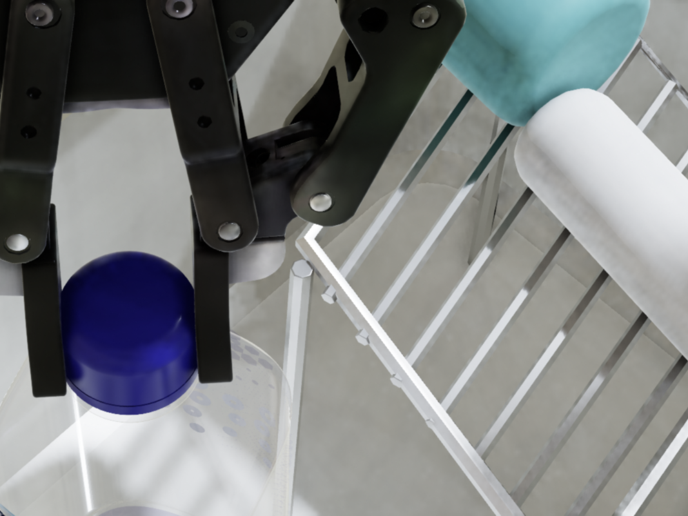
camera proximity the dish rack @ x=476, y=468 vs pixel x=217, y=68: pixel x=217, y=68
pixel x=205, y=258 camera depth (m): 0.513
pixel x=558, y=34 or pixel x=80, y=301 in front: pixel x=80, y=301
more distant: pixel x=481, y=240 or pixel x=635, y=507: pixel x=481, y=240
